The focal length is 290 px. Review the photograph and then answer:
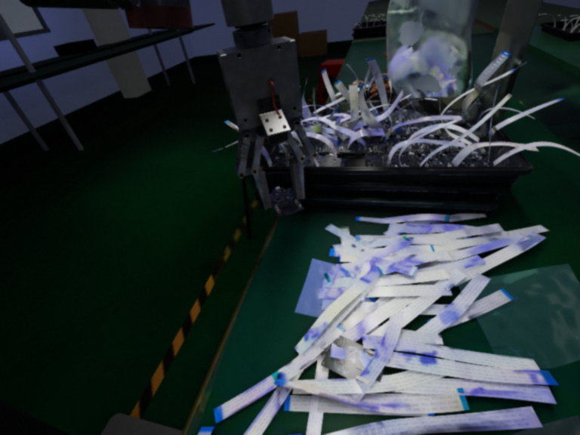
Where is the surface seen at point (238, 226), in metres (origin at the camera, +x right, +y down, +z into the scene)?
(-0.343, 0.063, 1.903)

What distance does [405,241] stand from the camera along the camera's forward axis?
17.43 inches

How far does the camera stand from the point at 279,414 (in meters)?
0.293

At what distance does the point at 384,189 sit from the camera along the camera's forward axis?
0.472 meters

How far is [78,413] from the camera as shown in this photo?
3.683 feet

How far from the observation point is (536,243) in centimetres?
40.2

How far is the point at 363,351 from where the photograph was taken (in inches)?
12.69

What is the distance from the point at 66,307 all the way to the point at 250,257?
3.327 feet

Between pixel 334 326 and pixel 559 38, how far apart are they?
180.3 cm

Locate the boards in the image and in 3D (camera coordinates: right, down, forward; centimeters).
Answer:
(353, 135), at (11.8, -15.4, 53.7)

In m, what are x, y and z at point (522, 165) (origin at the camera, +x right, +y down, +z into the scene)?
(0.337, -0.075, 0.416)

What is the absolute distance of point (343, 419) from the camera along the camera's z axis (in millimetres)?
283

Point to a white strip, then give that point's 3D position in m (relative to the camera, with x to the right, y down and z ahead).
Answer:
(255, 391), at (-0.037, 0.188, 0.309)

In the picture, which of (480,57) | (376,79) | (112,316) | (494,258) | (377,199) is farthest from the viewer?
(112,316)

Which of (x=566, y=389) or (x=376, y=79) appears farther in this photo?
(x=376, y=79)

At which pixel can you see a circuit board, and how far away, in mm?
(291, 205), 425 mm

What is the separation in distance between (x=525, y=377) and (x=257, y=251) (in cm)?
147.8

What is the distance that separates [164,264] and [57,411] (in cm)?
77.5

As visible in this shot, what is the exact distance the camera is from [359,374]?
303mm

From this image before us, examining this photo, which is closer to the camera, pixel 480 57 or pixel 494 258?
pixel 494 258

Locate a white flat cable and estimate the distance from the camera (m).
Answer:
[329,408], 0.291 m
